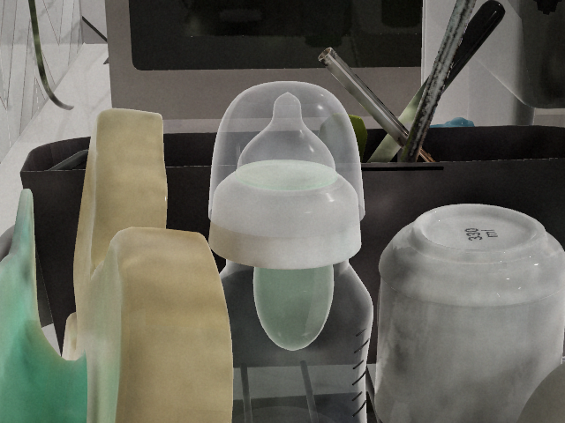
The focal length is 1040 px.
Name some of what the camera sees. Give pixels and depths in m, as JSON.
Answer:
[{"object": "drinking straw", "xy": [368, 95], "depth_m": 0.489}]

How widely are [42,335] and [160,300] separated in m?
0.08

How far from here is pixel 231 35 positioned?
3.346 ft

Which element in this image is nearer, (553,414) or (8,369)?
(8,369)

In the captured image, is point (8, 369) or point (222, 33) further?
point (222, 33)

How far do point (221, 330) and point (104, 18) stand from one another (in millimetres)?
1308

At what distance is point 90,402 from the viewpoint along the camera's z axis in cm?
29.3

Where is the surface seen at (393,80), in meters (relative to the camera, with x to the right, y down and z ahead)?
(0.111, -0.132, 1.043)

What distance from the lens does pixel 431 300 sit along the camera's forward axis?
0.43 meters

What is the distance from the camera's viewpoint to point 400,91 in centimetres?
104.7

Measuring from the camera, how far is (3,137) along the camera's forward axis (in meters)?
1.02

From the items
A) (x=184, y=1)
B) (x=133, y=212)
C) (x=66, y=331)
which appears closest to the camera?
(x=133, y=212)

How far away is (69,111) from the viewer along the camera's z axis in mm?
1175

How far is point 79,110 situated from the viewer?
1.18m

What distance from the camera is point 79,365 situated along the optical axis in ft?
0.97

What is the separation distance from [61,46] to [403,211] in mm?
911

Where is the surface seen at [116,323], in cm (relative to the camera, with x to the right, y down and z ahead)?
(-4.0, 2.7, 25.0)

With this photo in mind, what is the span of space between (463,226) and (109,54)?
63.6cm
